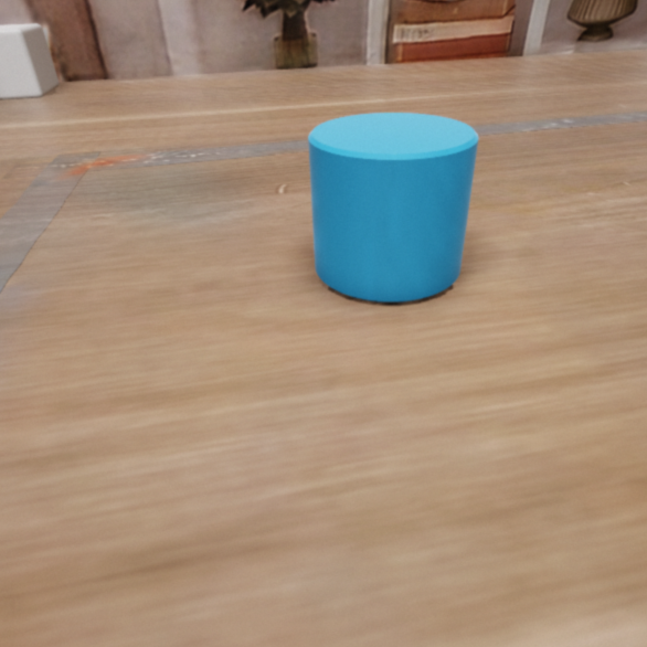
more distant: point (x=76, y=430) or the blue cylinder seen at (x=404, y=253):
the blue cylinder seen at (x=404, y=253)
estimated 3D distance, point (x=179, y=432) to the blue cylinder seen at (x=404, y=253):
2.6 inches
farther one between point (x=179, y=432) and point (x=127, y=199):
point (x=127, y=199)
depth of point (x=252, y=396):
4.1 inches
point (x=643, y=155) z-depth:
9.0 inches
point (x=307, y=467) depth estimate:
3.5 inches
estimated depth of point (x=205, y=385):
4.2 inches
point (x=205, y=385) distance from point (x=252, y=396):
0.4 inches
